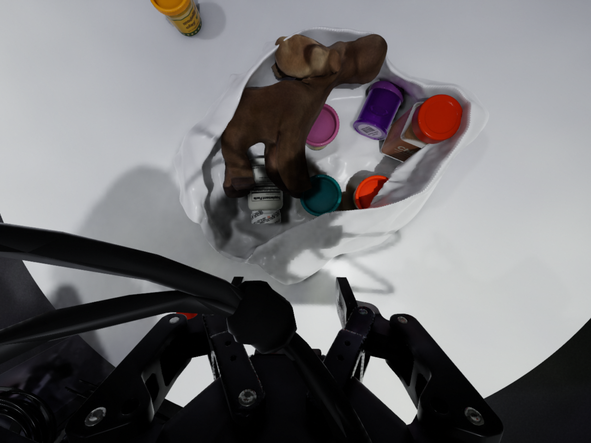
pre-approach gripper alignment for the play dough tub at [191, 26] - left 13.7cm, up 25.3cm
TCP aim correction toward the brown toy animal at [277, 118] - left 1.5cm, up 12.5cm
side offset from the fingertips to pixel [346, 140] - right 7.3cm
sideways and up-down end effector shift to pixel [458, 135] - right 15.7cm, up 10.8cm
pixel [291, 210] distance from fingertips - 18.0cm
